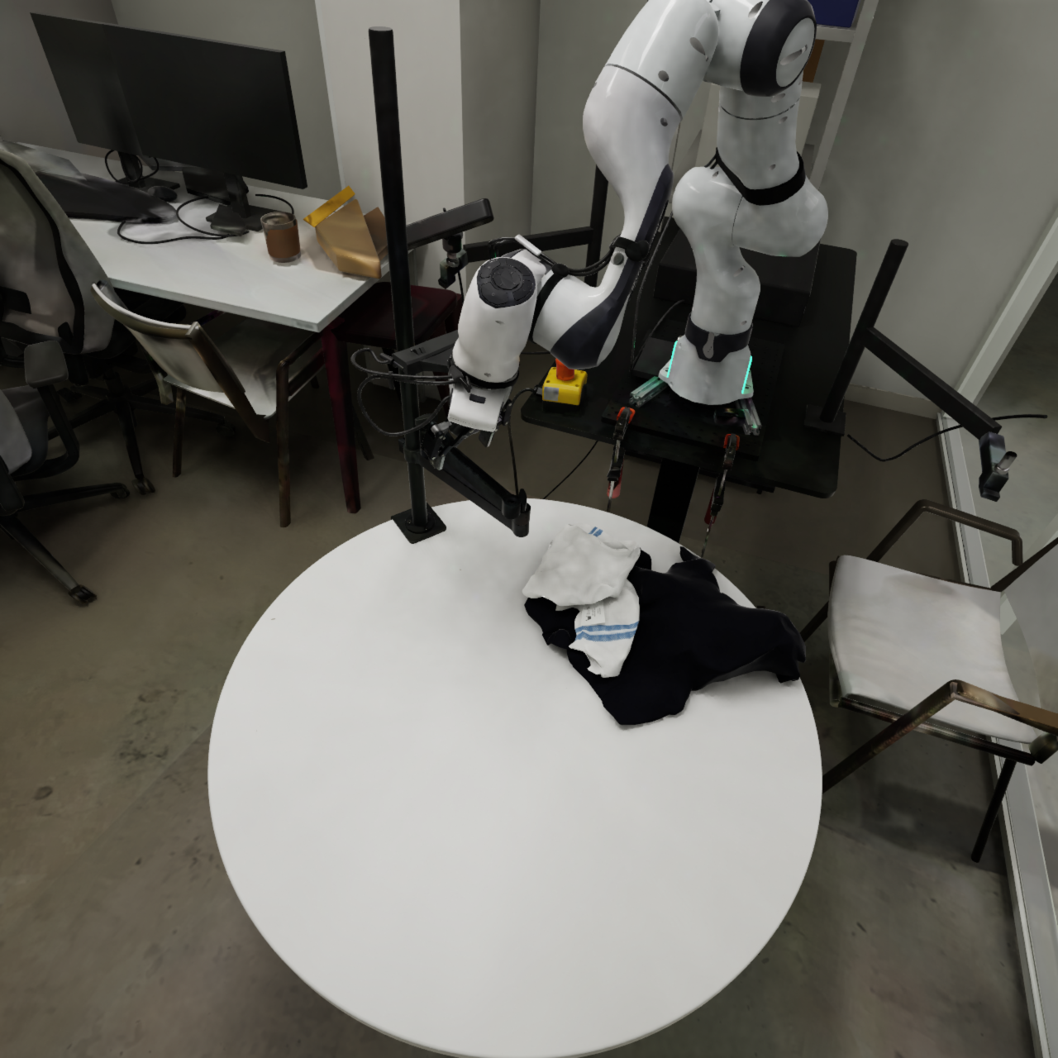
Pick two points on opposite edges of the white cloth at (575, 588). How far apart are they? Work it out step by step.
True size ≈ 19.9 cm
Edge pixels: (536, 570), (639, 619)
Apparent size = √((639 − 536)² + (619 − 570)²) = 114 px
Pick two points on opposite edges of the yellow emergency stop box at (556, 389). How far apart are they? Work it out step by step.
True size ≈ 10.5 cm
Edge pixels: (534, 386), (586, 394)
Apparent size = √((586 − 534)² + (394 − 386)²) = 53 px
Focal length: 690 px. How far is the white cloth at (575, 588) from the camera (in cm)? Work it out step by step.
Depth = focal length × true size ÷ apparent size = 690 × 19.9 ÷ 114 = 120.4 cm
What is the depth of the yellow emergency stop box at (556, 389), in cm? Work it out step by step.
Depth = focal length × true size ÷ apparent size = 690 × 10.5 ÷ 53 = 136.7 cm
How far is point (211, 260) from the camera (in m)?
2.04
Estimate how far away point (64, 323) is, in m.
2.02
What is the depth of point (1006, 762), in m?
1.39
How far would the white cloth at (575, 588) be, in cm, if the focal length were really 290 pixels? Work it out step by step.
Depth = focal length × true size ÷ apparent size = 290 × 19.9 ÷ 114 = 50.6 cm
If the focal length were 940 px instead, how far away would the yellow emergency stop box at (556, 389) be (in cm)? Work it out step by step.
Depth = focal length × true size ÷ apparent size = 940 × 10.5 ÷ 53 = 186.2 cm
